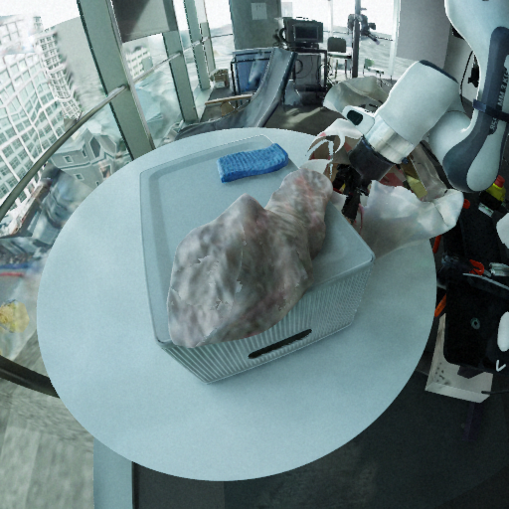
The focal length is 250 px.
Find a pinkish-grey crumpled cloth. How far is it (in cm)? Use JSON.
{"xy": [228, 268], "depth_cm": 20.4}
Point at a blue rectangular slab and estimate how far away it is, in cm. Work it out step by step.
Location: (252, 160)
Opposite edges: (218, 171), (288, 154)
Size in the image = √((288 - 218)² + (171 - 154)²) = 72 px
True size ≈ 11.5 cm
Distance = focal length × true size / size in the image = 250 × 11.5 / 72 = 39.9 cm
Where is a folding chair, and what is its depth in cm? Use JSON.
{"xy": [276, 71], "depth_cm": 129.8}
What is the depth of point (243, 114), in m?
1.663
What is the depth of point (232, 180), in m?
0.388
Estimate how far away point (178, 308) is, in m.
0.214
